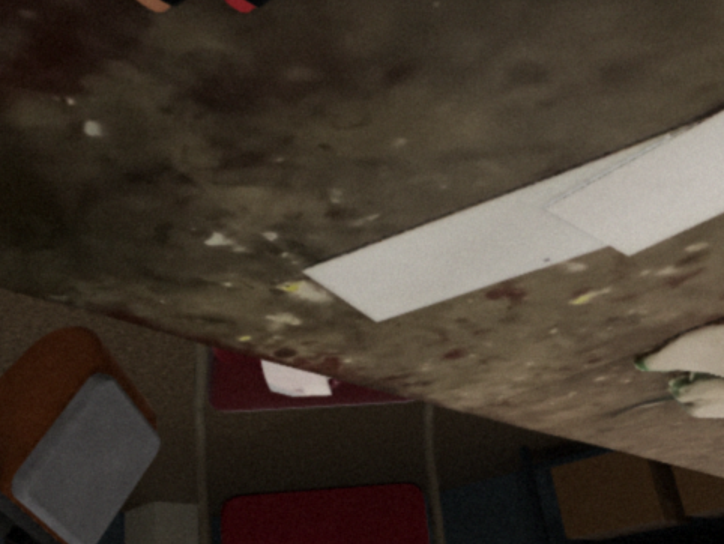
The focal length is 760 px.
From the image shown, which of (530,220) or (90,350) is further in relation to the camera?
(530,220)

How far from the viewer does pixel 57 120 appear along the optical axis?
0.881ft

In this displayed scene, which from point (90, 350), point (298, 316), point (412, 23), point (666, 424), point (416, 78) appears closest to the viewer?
point (90, 350)

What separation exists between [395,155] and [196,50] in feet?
0.322

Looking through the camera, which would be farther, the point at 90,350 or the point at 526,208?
the point at 526,208

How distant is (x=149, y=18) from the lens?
0.769 feet

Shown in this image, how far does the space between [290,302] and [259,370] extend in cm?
74.6

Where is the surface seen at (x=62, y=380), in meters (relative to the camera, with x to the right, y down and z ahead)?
(-0.050, 0.018, 0.123)

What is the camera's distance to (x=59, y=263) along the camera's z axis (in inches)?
14.04

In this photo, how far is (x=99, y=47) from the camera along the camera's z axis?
0.242 m

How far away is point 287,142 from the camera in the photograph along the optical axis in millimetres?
298

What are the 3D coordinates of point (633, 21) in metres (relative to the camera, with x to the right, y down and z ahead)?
(0.092, -0.085, 0.266)

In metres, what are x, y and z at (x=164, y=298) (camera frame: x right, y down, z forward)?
(-0.107, 0.014, 0.403)

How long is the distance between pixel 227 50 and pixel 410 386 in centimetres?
38.8

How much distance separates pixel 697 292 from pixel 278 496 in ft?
3.155

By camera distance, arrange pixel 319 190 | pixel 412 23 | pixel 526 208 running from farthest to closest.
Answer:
pixel 526 208 > pixel 319 190 > pixel 412 23

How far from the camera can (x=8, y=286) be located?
37.0 cm

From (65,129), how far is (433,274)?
20.9 cm

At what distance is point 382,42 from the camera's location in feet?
0.845

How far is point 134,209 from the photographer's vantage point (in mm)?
324

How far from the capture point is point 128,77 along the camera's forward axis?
0.836 ft
